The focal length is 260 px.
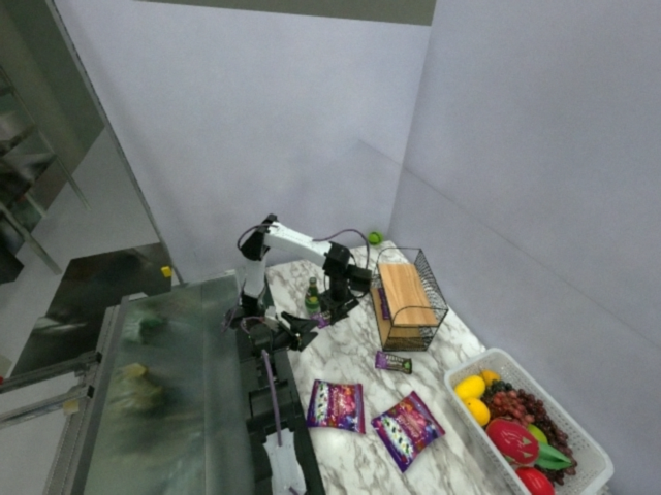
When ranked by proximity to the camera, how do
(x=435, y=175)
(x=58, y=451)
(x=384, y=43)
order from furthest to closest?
(x=435, y=175), (x=384, y=43), (x=58, y=451)

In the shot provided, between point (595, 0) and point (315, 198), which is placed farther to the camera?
point (315, 198)

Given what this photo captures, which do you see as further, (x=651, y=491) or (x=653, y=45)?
(x=651, y=491)

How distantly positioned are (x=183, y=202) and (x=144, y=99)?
33.9cm

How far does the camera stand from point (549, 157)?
665mm

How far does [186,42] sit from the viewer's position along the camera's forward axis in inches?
27.70

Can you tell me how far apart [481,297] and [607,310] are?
356 millimetres

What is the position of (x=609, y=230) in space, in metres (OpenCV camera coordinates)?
(0.633, -0.039, 0.587)

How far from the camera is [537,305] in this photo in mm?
775

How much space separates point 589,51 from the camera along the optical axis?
0.557 metres

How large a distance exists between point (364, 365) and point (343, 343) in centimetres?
10.5

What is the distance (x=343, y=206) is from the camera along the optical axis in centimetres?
125.2

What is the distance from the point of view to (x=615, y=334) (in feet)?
2.027

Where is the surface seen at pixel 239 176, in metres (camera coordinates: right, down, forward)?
(-0.346, -0.268, 0.980)

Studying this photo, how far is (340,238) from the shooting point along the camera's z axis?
1.376 metres

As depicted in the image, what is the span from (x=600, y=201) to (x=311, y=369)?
2.978 ft

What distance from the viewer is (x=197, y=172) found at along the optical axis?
3.009 feet
